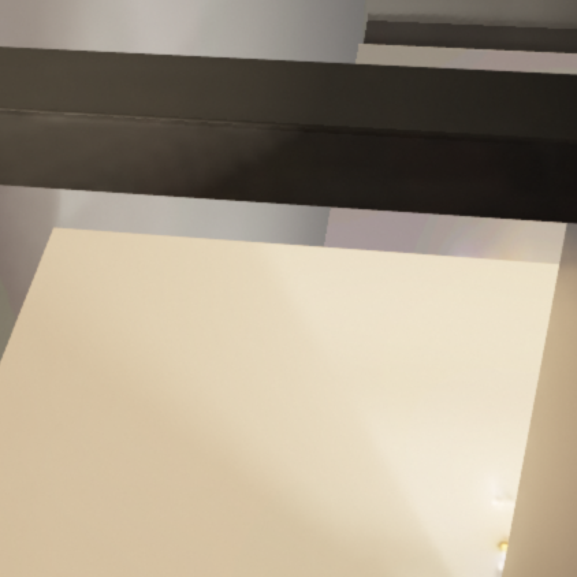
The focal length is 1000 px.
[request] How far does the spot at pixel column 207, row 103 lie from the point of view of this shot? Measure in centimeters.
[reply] Its depth is about 54.5 centimeters.
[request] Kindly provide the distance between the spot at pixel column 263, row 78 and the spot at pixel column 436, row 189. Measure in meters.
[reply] My estimate is 0.115 meters.
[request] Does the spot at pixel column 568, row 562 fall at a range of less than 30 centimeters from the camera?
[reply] no
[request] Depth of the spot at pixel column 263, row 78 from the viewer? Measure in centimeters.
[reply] That's 55.7 centimeters.
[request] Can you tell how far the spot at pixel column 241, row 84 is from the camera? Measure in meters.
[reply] The camera is 0.555 meters from the spot at pixel column 241, row 84.
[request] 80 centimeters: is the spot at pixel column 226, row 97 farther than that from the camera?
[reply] no
